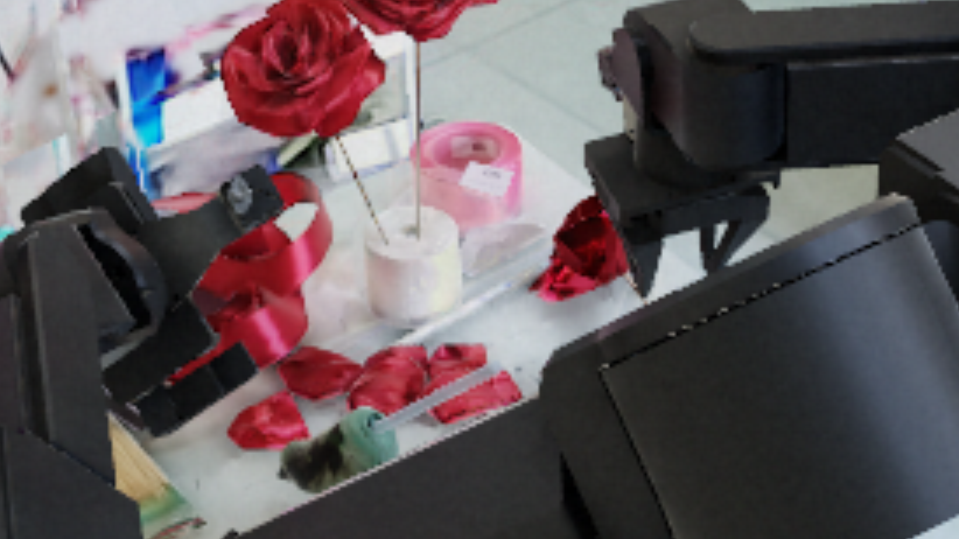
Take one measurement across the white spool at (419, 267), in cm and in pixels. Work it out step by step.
Physical size ~ 6.0 cm
Opposite edges: (364, 267), (461, 267)
Size in the image = 461 - 364 = 97 px
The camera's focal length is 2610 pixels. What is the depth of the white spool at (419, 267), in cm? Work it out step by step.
Distance = focal length * physical size / size in the image = 2610 * 6.0 / 97 = 161.4 cm
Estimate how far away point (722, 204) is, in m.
1.516
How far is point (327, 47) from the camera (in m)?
1.442
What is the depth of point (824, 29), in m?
1.392
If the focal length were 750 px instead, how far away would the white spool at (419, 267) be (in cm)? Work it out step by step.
Distance = focal length * physical size / size in the image = 750 * 6.0 / 97 = 46.4 cm
